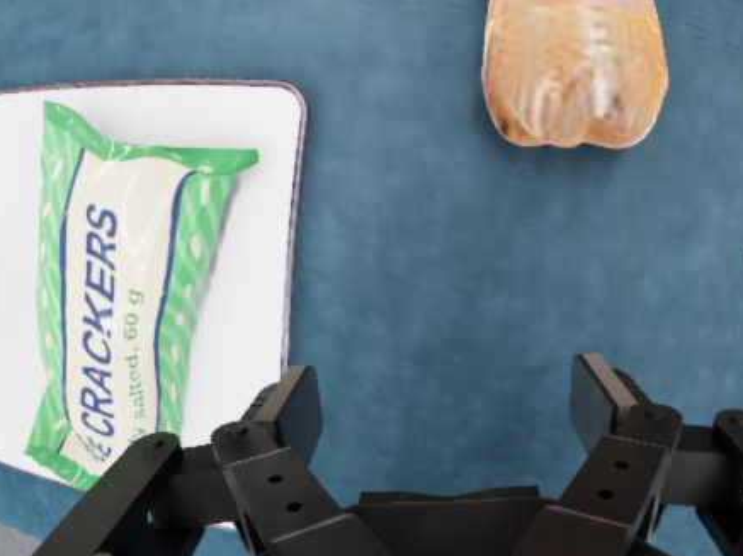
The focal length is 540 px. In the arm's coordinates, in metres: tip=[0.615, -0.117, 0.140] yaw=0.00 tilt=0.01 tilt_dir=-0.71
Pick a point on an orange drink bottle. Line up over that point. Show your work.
Orange drink bottle: pixel (556, 53)
Spot straight below the gripper: (441, 312)
Error right in the image ≈ 0.037 m
Error up in the image ≈ 0.097 m
Image right, in the arm's axes = (cos(yaw), sin(yaw)) = (cos(0.00), sin(0.00)) = (1.000, 0.000)
Image up, in the arm's axes = (-sin(yaw), cos(yaw)) = (0.000, 1.000)
Move = error right × image right + error up × image up = 0.037 × (1.000, 0.000) + 0.097 × (0.000, 1.000) = (0.037, 0.097) m
New position = tip + move = (0.615, -0.117) + (0.037, 0.097) = (0.652, -0.020) m
Distance to move = √(0.037² + 0.097²) = 0.104 m
Lined up to begin with (within 0.02 m)? 0.104 ≥ 0.02, so no
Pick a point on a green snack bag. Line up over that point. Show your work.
Green snack bag: pixel (106, 298)
Spot straight below the gripper: (441, 312)
Error right in the image ≈ -0.130 m
Error up in the image ≈ 0.025 m
Image right, in the arm's axes = (cos(yaw), sin(yaw)) = (cos(0.00), sin(0.00)) = (1.000, 0.000)
Image up, in the arm's axes = (-sin(yaw), cos(yaw)) = (0.000, 1.000)
Move = error right × image right + error up × image up = -0.130 × (1.000, 0.000) + 0.025 × (0.000, 1.000) = (-0.130, 0.025) m
New position = tip + move = (0.615, -0.117) + (-0.130, 0.025) = (0.485, -0.092) m
Distance to move = √((-0.130)² + 0.025²) = 0.132 m
Lined up to begin with (within 0.02 m)? 0.132 ≥ 0.02, so no
